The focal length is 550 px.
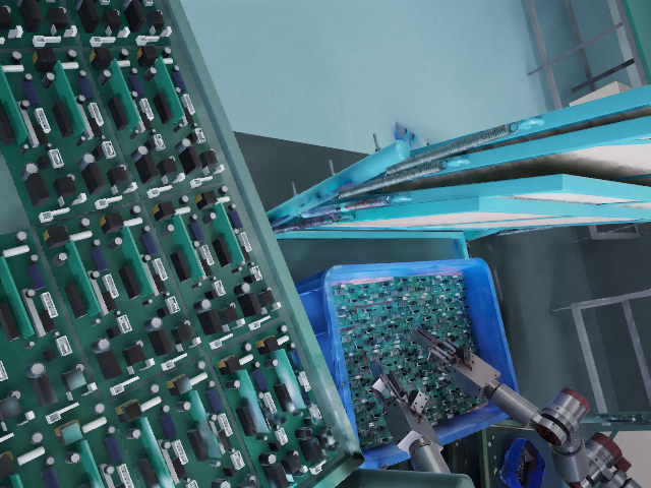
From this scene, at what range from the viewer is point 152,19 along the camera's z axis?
2.304 ft

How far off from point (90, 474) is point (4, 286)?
19.8 centimetres

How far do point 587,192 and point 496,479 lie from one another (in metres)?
1.274

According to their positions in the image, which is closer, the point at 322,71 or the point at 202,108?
the point at 202,108

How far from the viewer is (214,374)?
647mm

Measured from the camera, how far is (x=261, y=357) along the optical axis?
0.691m

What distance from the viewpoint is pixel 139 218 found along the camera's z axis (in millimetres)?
629

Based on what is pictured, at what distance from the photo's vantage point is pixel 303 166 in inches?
89.43

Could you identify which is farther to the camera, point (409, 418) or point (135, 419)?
point (409, 418)

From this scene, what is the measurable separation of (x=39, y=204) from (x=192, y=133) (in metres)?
0.205

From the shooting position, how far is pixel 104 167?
2.054 ft

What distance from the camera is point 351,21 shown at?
2.731m

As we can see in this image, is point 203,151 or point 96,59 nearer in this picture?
point 96,59

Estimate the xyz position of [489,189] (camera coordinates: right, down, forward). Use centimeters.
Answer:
(23.5, -7.8, 79.0)

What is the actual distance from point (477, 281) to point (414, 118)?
1501mm

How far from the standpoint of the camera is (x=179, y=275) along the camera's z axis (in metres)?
0.644

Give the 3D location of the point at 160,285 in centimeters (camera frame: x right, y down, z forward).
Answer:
(-18.7, 4.7, 62.5)
